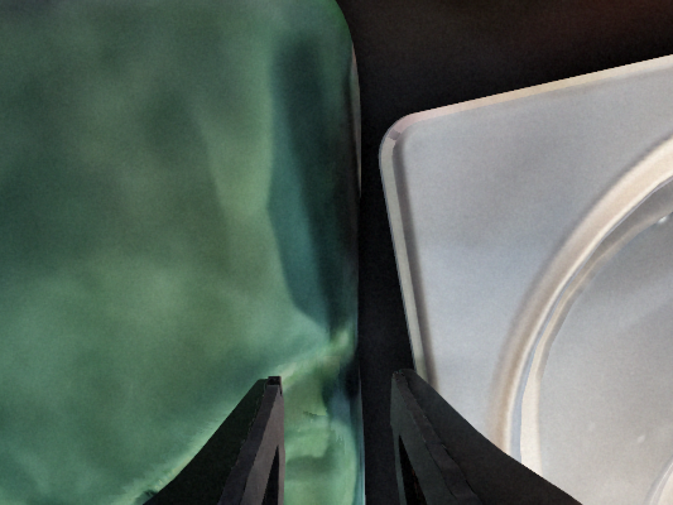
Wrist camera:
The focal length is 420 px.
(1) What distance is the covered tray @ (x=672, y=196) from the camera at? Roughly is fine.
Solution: 11 cm
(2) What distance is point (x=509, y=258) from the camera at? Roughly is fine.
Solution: 10 cm
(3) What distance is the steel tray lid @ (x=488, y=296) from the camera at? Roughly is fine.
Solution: 10 cm
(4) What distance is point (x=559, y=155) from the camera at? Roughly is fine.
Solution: 10 cm
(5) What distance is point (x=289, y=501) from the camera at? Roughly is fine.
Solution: 13 cm
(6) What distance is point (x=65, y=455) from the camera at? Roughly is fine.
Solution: 12 cm
